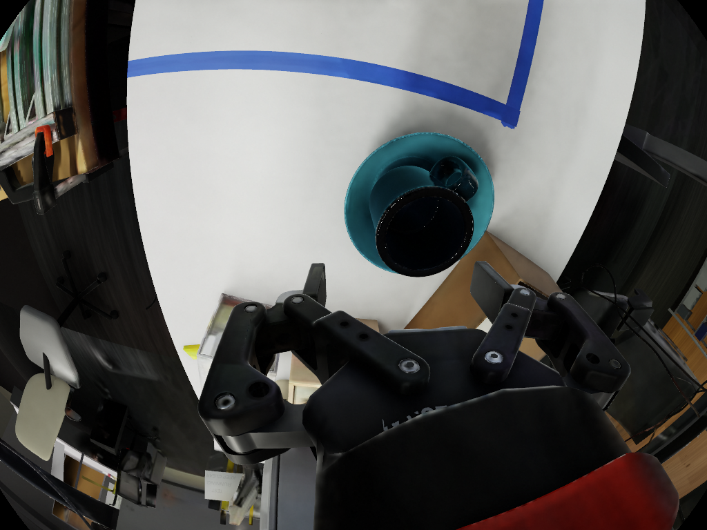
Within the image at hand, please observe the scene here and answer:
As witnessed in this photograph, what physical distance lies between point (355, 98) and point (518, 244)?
34.0cm

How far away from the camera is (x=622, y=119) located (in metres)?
0.29

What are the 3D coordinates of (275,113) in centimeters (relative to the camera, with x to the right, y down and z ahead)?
(-9.1, -17.7, 29.7)

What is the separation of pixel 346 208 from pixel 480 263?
18.2cm

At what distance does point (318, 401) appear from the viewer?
0.231 feet

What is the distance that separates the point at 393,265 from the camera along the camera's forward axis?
0.980 ft

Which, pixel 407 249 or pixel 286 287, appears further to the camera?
pixel 286 287

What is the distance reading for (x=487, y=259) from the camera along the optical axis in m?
0.38

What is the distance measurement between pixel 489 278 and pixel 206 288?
1.425ft

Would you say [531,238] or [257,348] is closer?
[257,348]

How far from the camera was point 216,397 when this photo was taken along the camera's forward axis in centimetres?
6.7

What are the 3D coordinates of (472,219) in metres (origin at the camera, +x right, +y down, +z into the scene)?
(0.121, -0.047, 0.273)

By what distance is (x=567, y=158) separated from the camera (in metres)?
0.34

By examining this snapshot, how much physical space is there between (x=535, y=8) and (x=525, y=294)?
1.294 feet

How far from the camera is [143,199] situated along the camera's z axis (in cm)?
33.7

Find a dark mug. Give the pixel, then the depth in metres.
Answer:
(407, 217), 0.355 metres

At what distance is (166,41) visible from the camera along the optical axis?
22.2 centimetres

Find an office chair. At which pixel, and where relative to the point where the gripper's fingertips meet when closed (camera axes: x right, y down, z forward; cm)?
(45,330), offset (-147.3, 30.5, 59.9)
